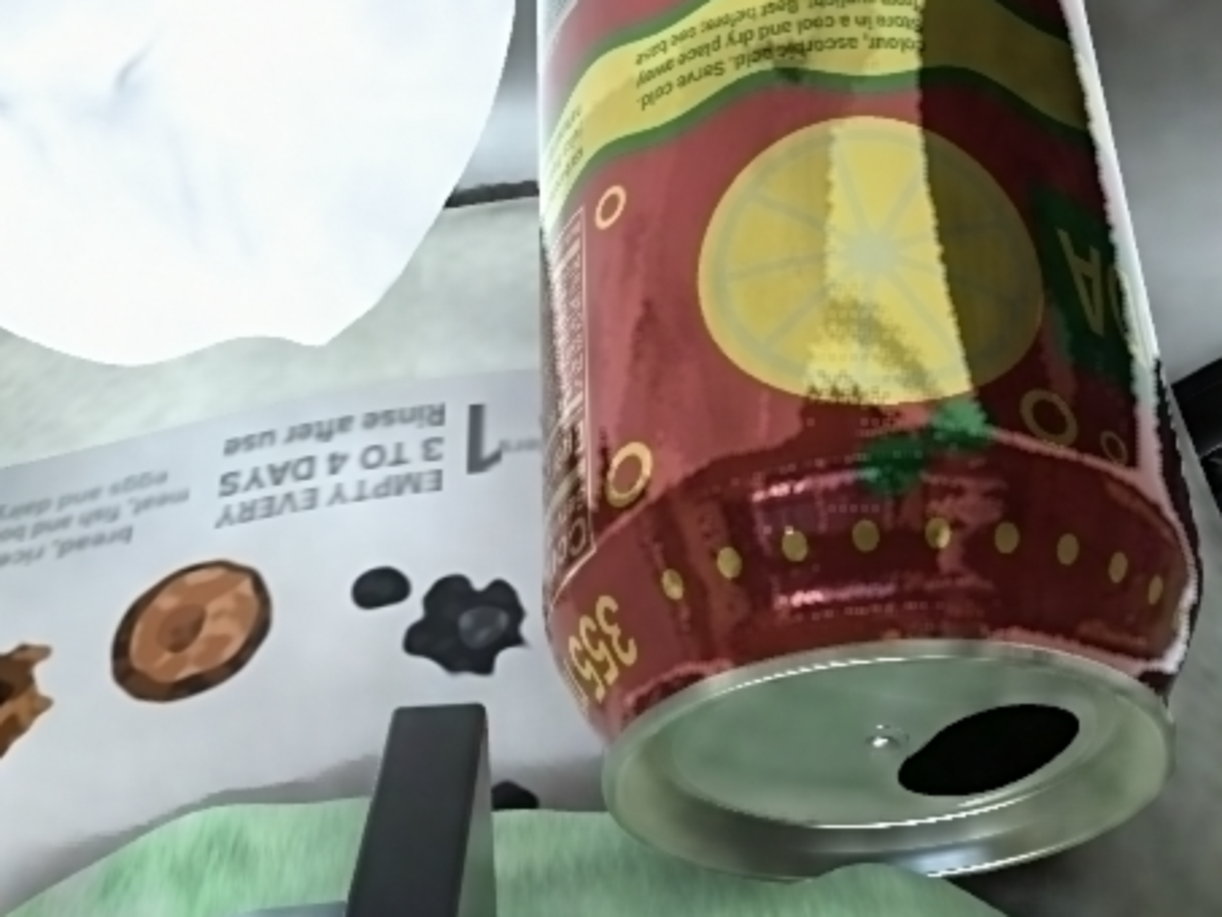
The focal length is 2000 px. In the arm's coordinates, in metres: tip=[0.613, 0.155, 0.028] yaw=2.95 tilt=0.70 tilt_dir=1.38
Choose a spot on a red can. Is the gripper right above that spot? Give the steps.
Red can: at (829, 101)
Where the gripper would land: (993, 664)
Offset right in the image: about -0.009 m
Offset up in the image: about 0.006 m
Image right, in the arm's axes = (cos(yaw), sin(yaw)) = (cos(2.95), sin(2.95)) = (-0.982, 0.190)
Image up, in the arm's axes = (-sin(yaw), cos(yaw)) = (-0.190, -0.982)
Move = offset right * image right + offset up * image up = -0.009 * (-0.982, 0.190) + 0.006 * (-0.190, -0.982) = (0.008, -0.008) m
Target = tip + move = (0.613, 0.155) + (0.008, -0.008) = (0.621, 0.147) m
Length of the move = sqrt(0.008^2 + (-0.008)^2) = 0.011 m
Lined up (within 0.02 m)? 0.011 < 0.02, so yes
